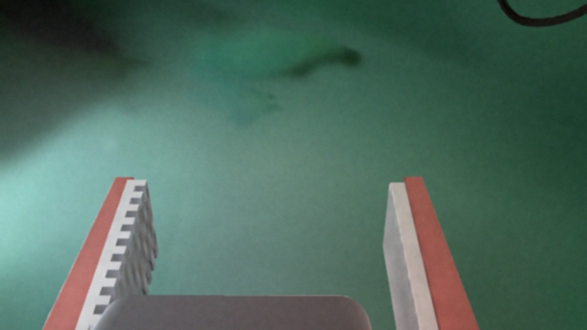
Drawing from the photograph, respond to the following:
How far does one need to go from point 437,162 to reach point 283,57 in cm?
30.7

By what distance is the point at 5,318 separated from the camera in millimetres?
1005

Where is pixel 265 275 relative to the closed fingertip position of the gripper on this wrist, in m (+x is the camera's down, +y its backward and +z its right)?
(0.162, -0.878, -0.038)

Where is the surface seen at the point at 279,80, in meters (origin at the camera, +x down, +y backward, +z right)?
(-0.141, -1.082, -0.024)

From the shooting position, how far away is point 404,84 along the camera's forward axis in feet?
3.543

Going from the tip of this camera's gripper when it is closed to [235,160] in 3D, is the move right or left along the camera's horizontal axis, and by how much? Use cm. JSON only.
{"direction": "left", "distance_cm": 8.9}

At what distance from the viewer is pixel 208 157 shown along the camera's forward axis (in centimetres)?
105.6

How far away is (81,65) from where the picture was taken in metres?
1.087

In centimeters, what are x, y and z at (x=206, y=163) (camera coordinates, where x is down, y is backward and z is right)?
(-0.2, -105.3, -14.0)

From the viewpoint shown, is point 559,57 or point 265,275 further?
point 559,57

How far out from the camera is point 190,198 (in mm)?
1042

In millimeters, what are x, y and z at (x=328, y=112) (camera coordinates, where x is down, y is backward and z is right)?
(-86, -1071, 58)

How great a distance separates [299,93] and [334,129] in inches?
3.32

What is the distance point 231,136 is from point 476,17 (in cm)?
45.9

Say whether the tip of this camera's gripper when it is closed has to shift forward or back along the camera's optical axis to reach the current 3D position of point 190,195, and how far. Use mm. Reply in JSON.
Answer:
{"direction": "forward", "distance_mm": 903}

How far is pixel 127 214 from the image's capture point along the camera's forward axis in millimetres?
126

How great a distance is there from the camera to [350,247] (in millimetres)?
1027

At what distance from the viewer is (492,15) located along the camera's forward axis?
43.49 inches

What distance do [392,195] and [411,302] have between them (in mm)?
27

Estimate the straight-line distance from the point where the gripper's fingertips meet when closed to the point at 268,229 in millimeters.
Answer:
897

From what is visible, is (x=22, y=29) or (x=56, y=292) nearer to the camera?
(x=56, y=292)

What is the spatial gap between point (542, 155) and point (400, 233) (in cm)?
101.0

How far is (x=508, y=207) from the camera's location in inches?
40.90

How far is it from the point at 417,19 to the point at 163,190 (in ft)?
1.672
